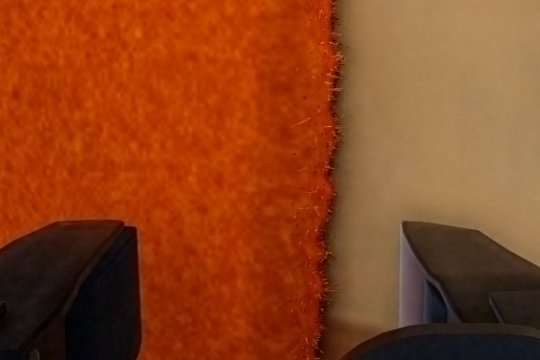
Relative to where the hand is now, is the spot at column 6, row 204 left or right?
Left.
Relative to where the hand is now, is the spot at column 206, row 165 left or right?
Left.
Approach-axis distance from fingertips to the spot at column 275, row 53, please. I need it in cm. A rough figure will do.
Approx. 3 centimetres.
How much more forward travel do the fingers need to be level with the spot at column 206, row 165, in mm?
Approx. 34 millimetres.
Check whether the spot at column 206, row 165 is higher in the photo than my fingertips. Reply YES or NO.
YES.
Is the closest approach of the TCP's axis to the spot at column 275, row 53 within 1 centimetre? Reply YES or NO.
NO.
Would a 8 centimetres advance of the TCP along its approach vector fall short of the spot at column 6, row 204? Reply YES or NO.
NO.
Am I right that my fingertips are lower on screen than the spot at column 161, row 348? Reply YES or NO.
NO.
